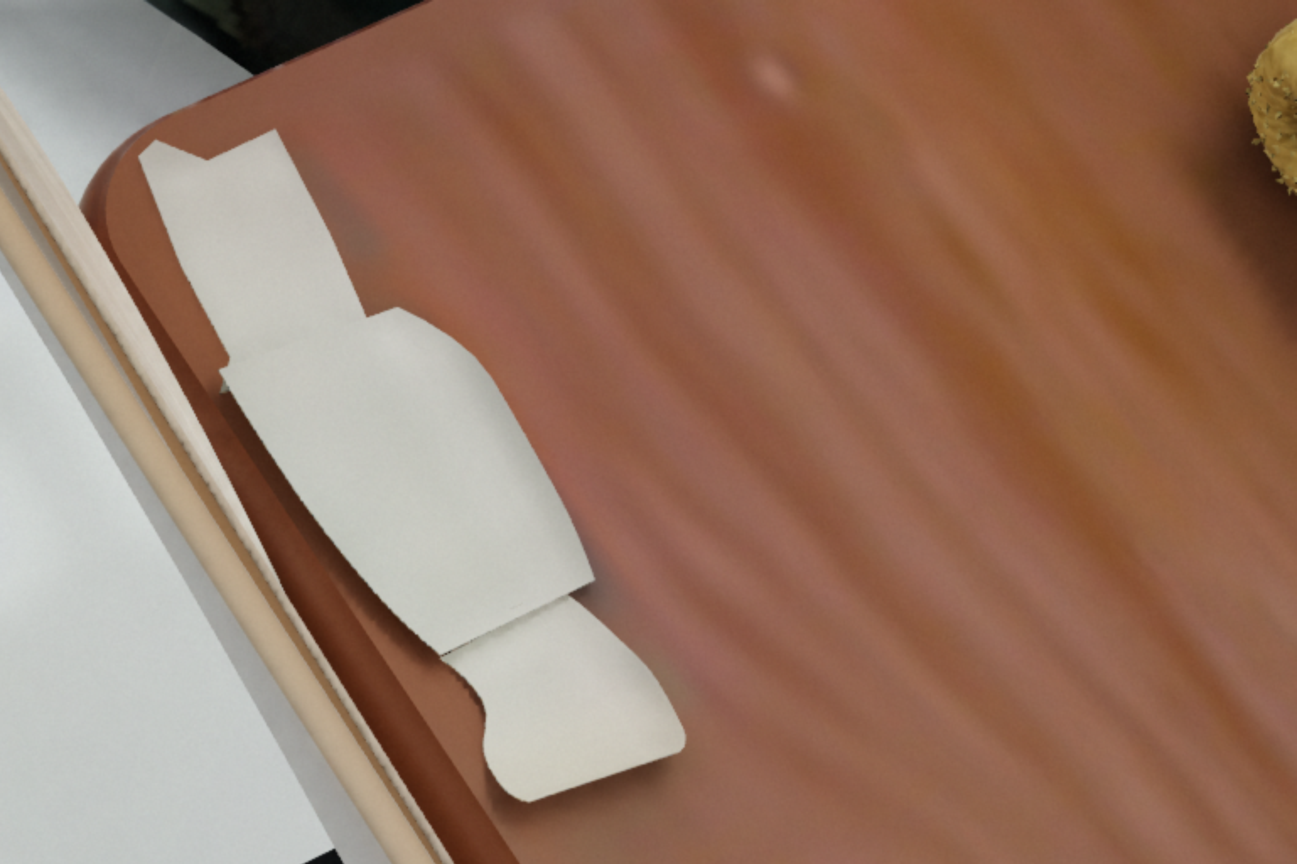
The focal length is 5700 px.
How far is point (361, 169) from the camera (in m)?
0.763
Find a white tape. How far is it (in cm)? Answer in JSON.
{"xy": [474, 520], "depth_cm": 73.1}
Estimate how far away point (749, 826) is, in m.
0.714
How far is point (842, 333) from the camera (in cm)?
75.3
